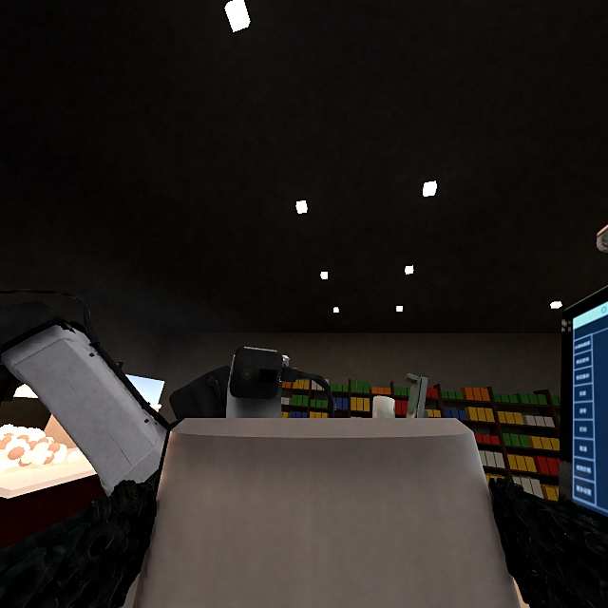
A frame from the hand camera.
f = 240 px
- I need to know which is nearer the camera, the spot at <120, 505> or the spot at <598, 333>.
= spot at <120, 505>
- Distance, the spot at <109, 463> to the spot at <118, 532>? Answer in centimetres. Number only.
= 23.4
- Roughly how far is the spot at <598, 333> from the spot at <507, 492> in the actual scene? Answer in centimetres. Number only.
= 38.4
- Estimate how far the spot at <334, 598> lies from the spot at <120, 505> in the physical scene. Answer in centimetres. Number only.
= 4.9
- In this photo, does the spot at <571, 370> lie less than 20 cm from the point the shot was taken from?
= No.
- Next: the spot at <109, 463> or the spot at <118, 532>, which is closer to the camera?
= spot at <118, 532>
